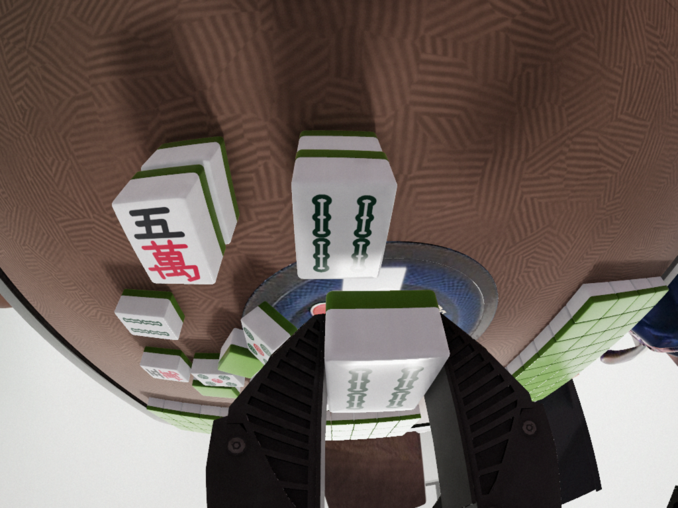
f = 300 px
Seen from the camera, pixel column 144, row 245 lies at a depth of 11.1 cm.
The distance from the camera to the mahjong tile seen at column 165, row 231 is 10.7 cm.
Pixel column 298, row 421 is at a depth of 7.1 cm.
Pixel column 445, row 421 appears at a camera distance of 7.7 cm.
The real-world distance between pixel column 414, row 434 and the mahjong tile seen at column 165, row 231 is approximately 128.5 cm.
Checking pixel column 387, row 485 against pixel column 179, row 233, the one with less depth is pixel column 179, row 233.
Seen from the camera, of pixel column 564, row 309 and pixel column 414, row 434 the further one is pixel column 414, row 434.
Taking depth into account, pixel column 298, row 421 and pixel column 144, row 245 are 9.5 cm apart.
